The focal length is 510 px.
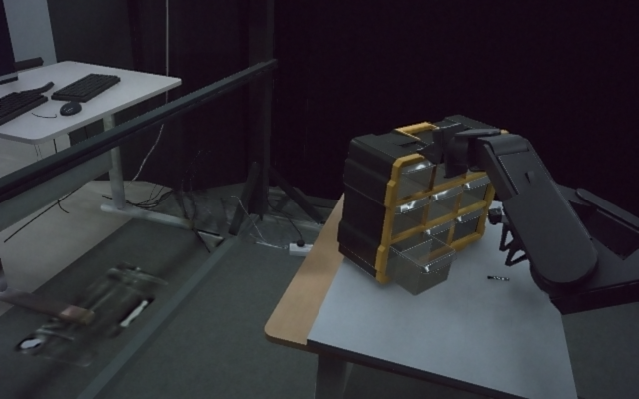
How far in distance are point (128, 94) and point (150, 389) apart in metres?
1.08

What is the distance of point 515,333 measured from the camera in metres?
1.05

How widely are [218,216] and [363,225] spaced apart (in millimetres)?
1597

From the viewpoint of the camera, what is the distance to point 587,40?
6.473 feet

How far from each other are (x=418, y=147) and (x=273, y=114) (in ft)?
4.96

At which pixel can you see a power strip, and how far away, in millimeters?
[302,247], 2357 millimeters

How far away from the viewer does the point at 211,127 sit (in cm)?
273.6

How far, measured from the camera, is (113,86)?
2.03 meters

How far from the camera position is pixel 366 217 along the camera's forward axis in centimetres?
112.4

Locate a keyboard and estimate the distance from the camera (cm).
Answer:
(84, 85), 193.5 cm

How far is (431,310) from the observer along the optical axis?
43.18 inches

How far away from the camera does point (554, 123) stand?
7.098 ft

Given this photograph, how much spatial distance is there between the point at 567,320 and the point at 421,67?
1.22m

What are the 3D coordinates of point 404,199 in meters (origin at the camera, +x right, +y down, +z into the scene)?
(0.182, -0.001, 1.083)

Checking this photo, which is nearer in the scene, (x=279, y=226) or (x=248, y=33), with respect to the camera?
(x=248, y=33)

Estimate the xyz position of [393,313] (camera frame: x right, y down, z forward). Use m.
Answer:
(0.158, 0.243, 1.079)

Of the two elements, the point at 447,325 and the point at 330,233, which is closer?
the point at 447,325

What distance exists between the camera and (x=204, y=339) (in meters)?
1.82

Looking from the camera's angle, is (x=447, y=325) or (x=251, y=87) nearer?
(x=447, y=325)
